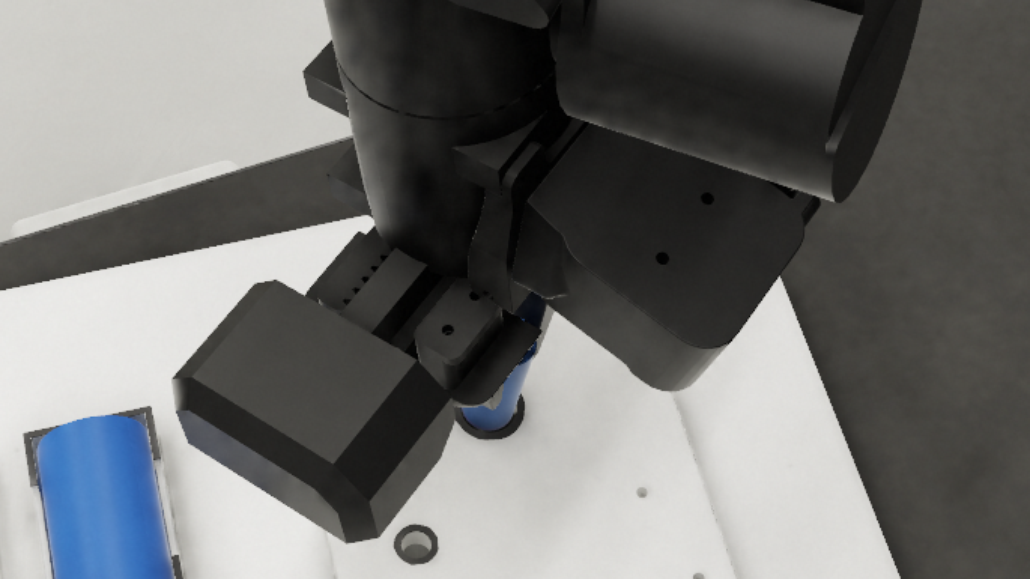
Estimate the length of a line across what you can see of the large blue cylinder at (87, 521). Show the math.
True span ≈ 3.2 cm
Edges: (48, 529), (160, 509)
Span in the image = √((160 − 48)² + (529 − 509)²) = 114 px
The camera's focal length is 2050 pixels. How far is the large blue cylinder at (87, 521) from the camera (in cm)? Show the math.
Distance = focal length × true span / span in the image = 2050 × 3.2 / 114 = 57.5 cm
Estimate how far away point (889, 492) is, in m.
0.62
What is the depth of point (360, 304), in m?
0.51
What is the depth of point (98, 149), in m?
1.32
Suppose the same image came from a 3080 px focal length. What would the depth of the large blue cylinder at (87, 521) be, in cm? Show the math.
Distance = focal length × true span / span in the image = 3080 × 3.2 / 114 = 86.5 cm
